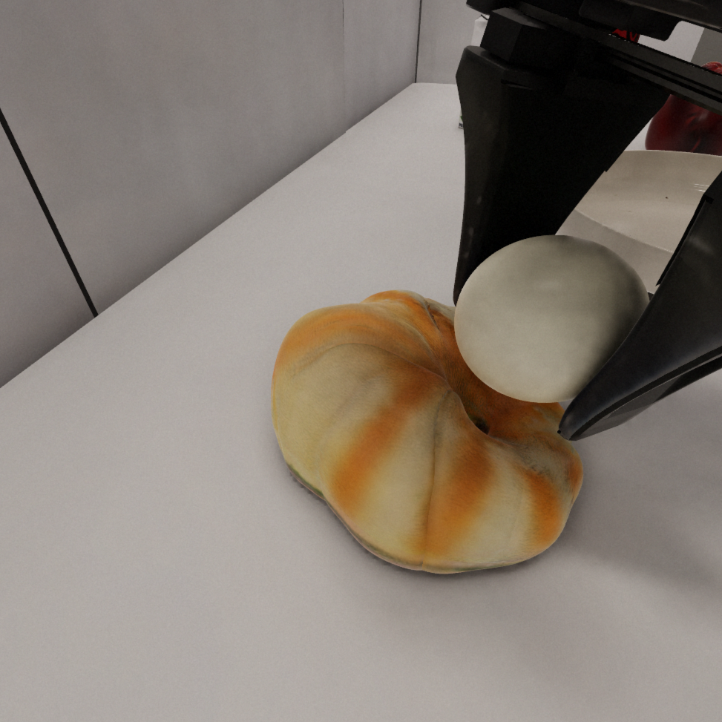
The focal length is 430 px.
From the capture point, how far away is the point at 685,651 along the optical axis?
108 millimetres

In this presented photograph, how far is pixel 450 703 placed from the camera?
0.100m

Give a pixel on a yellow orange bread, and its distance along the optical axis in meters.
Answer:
(379, 358), 0.126 meters

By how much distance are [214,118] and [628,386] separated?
29.5 centimetres

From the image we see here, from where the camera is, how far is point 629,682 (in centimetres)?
10.3

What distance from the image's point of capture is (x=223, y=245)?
0.285 m

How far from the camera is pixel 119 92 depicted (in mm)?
213

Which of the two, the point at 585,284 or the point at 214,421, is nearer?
the point at 585,284

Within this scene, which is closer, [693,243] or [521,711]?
[693,243]

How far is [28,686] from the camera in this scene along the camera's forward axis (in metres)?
0.104

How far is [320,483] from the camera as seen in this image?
0.130 m

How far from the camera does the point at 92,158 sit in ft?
0.674

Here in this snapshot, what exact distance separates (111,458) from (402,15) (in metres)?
0.762

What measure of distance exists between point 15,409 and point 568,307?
20.2 cm

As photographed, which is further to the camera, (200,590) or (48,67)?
(48,67)

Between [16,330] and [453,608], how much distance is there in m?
0.204

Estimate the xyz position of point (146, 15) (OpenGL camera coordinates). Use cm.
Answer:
(-10.8, 17.5, -22.0)

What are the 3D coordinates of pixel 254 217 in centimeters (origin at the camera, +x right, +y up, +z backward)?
(-7.9, 10.7, -32.0)
